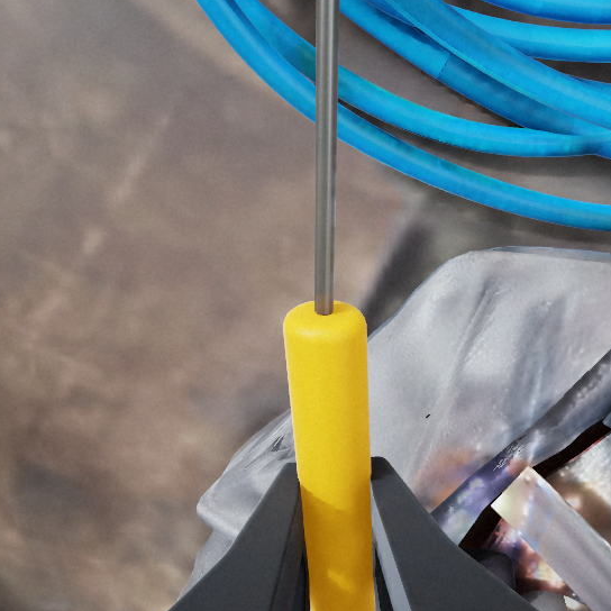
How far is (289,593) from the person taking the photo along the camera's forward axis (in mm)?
83

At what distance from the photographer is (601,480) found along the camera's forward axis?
0.880ft

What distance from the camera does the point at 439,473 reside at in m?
0.24

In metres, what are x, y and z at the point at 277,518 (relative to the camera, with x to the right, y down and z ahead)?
(-0.004, 0.029, 0.090)

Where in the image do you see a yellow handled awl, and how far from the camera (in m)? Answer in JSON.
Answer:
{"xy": [315, 353], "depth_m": 0.088}

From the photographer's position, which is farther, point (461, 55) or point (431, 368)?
point (431, 368)

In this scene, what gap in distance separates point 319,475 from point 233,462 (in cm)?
19.4

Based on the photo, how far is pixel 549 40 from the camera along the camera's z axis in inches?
8.20

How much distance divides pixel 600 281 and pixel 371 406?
9.0cm

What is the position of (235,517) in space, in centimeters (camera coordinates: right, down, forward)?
(-2.7, 8.3, 26.4)

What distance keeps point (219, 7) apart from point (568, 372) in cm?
16.4

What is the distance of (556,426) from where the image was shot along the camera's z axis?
0.809ft

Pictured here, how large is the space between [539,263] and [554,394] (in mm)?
47

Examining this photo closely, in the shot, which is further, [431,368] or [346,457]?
[431,368]

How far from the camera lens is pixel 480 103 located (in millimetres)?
230

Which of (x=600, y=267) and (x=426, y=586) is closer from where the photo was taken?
(x=426, y=586)

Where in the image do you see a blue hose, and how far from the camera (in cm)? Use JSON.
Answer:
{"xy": [438, 19], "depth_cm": 18.4}

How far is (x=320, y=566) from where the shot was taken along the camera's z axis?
108mm

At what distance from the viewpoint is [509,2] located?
0.20 m
